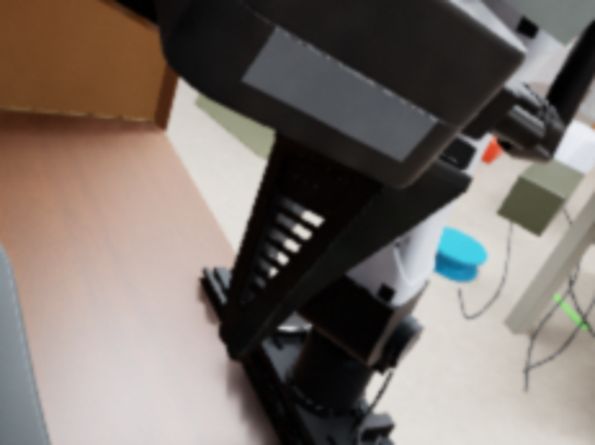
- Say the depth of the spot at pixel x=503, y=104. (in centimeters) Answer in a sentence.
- The spot at pixel x=503, y=104 is at a depth of 10.3 cm.
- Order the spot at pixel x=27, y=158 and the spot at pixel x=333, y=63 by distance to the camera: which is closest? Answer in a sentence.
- Of the spot at pixel x=27, y=158 and the spot at pixel x=333, y=63, the shallower in depth is the spot at pixel x=333, y=63.
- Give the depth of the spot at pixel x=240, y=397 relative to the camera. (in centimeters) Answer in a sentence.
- The camera depth at the spot at pixel x=240, y=397 is 60.0 cm.
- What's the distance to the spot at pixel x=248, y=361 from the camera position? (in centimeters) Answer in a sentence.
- The distance from the camera to the spot at pixel x=248, y=361 comes out to 62.1 cm.
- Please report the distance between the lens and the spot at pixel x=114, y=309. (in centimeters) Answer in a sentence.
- In camera coordinates, the spot at pixel x=114, y=309 has a depth of 63.8 cm.
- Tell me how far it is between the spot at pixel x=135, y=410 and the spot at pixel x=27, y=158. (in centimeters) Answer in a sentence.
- The 3D distance between the spot at pixel x=135, y=410 and the spot at pixel x=27, y=158 comes to 40.7 cm.
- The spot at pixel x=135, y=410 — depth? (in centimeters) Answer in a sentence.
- The range from the camera to the spot at pixel x=135, y=410 is 54.5 cm.
